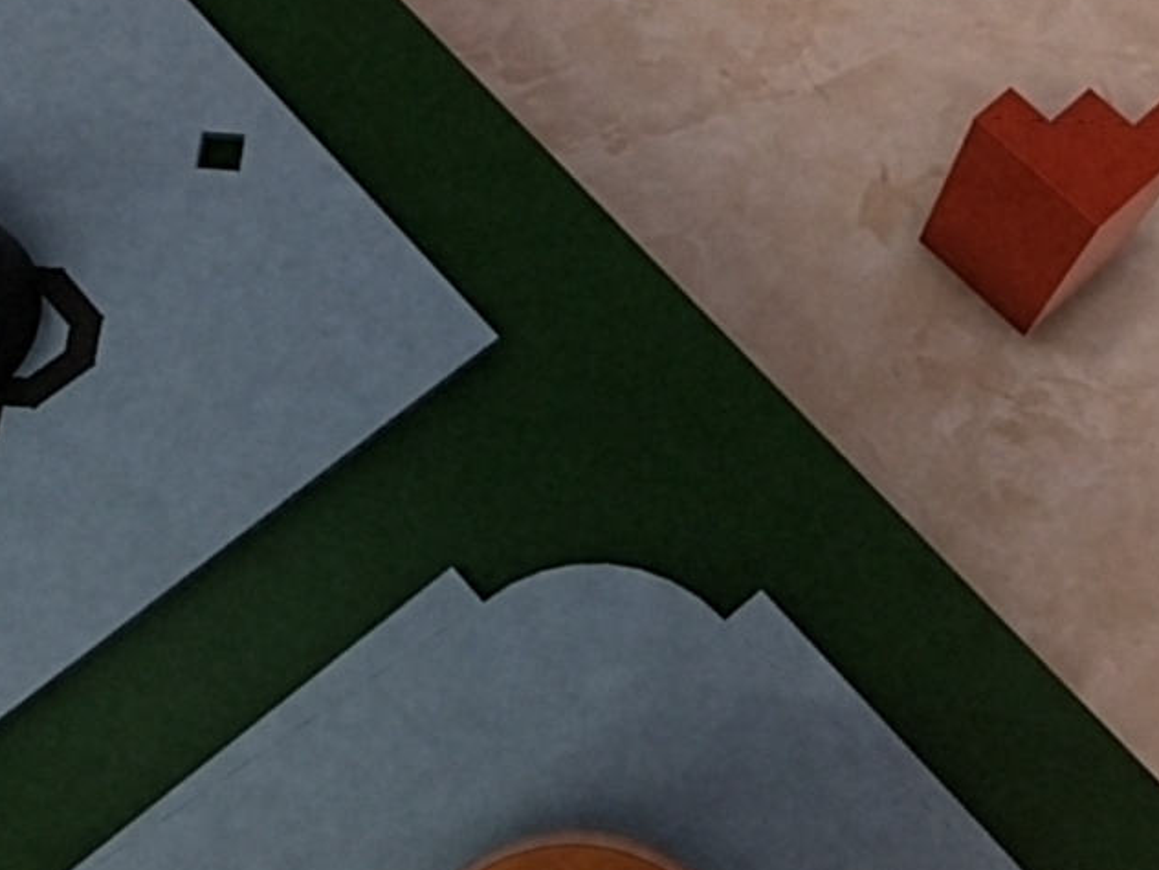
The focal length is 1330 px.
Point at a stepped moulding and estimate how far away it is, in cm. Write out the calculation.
Location: (1068, 193)
Edges: (963, 282), (1113, 107)
Size in the image = √((1113 - 963)² + (282 - 107)²) = 230 px
Actual size ≈ 5.9 cm
Depth = focal length × actual size / size in the image = 1330 × 5.9 / 230 = 34.1 cm
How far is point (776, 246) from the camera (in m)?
0.368
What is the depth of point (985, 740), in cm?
23.8
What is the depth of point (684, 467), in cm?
25.1
